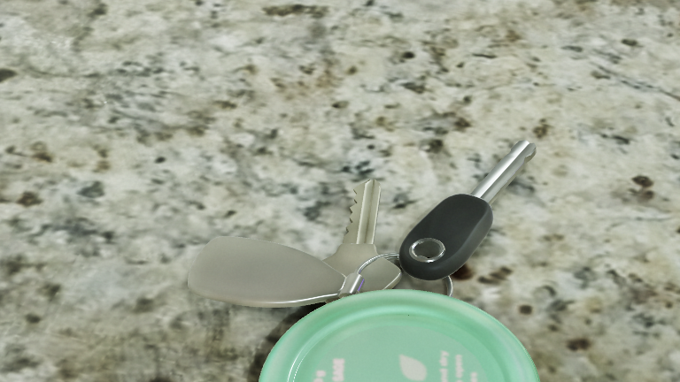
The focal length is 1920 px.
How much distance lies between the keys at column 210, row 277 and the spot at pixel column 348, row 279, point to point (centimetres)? 3.7 cm
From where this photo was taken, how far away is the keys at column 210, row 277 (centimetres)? 51.1 cm
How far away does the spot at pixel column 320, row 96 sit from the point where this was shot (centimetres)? 57.1 cm
